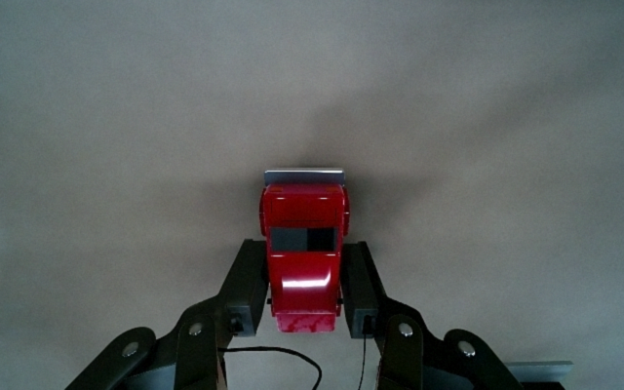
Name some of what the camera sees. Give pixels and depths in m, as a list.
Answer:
- red toy car [316, 233]: 0.105 m

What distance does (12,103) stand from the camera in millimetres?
119

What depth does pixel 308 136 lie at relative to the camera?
12.7cm

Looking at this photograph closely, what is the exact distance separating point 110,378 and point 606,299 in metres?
0.336

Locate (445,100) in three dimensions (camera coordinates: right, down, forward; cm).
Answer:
(7.2, -5.1, 11.9)

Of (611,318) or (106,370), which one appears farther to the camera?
(611,318)

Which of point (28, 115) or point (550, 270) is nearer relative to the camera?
point (28, 115)

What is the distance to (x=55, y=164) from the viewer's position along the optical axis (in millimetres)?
134

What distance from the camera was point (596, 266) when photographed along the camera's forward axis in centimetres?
17.0

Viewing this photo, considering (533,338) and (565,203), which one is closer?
(565,203)

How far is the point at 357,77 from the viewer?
11.4 centimetres

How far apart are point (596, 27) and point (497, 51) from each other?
0.147 ft

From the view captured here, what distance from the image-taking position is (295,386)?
249mm

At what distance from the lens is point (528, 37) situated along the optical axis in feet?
0.349

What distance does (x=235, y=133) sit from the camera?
0.413ft

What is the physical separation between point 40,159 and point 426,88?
0.752ft

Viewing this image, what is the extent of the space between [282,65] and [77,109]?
116 mm

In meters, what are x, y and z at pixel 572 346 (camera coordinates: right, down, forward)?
(0.258, 0.150, 0.216)
